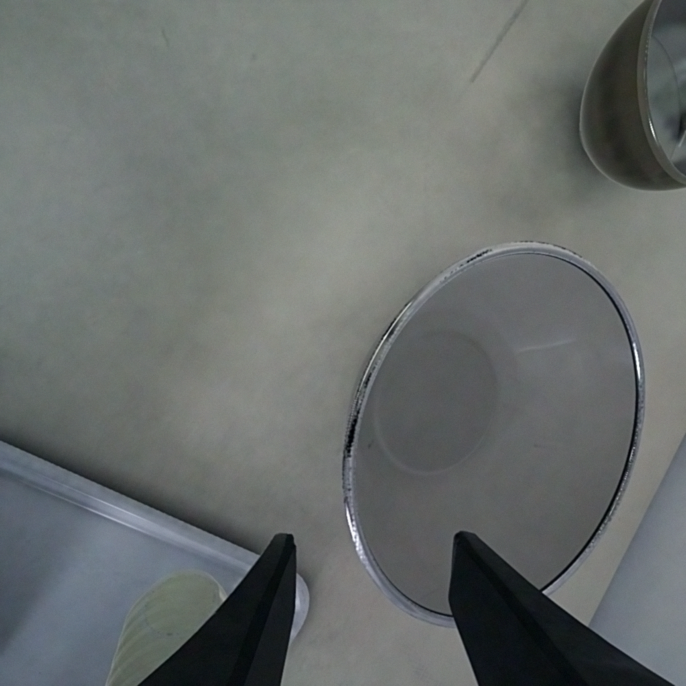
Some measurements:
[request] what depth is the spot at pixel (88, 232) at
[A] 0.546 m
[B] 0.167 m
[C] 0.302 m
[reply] [B] 0.167 m
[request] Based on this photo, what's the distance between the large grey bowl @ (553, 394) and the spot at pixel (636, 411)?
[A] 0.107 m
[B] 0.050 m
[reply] [B] 0.050 m
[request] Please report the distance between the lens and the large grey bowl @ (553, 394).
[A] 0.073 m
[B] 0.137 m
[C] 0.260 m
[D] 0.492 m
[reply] [C] 0.260 m
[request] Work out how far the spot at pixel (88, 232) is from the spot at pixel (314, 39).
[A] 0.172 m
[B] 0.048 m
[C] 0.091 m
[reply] [A] 0.172 m
